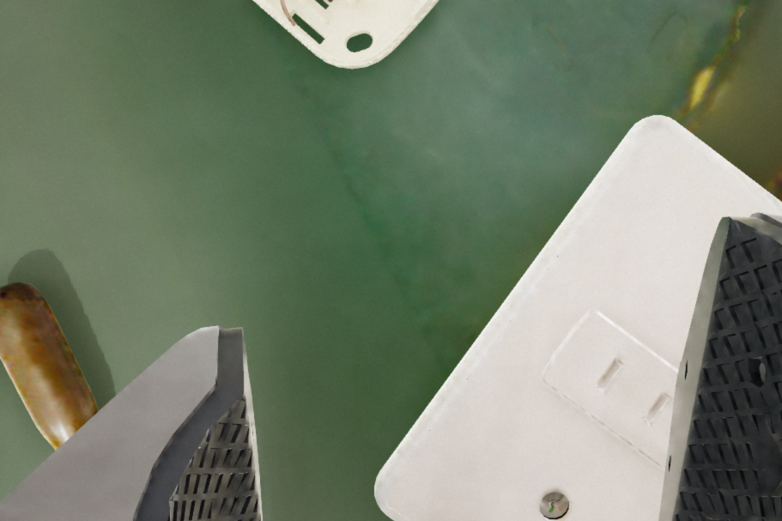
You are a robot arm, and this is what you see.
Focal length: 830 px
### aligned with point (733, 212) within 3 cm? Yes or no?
no

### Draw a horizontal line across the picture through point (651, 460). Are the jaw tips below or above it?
above

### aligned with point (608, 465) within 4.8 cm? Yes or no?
no

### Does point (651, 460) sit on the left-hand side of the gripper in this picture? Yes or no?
no

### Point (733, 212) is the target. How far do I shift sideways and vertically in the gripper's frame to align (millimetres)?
65 mm to the right, 24 mm down

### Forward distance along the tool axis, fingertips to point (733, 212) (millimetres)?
91 mm

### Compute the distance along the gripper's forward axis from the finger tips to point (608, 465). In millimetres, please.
65 mm

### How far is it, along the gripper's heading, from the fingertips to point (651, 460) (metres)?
0.066 m

